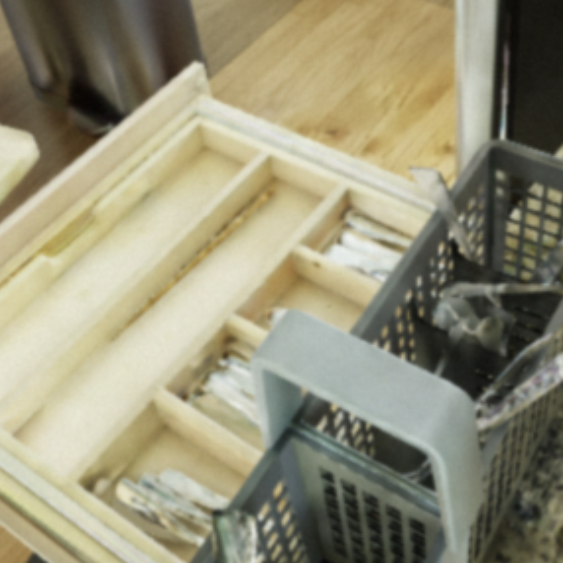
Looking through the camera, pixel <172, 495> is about 76.5 centimeters away.
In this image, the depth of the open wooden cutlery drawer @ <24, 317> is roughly 91.6 centimeters.
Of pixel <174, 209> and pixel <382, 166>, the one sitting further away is pixel <382, 166>.
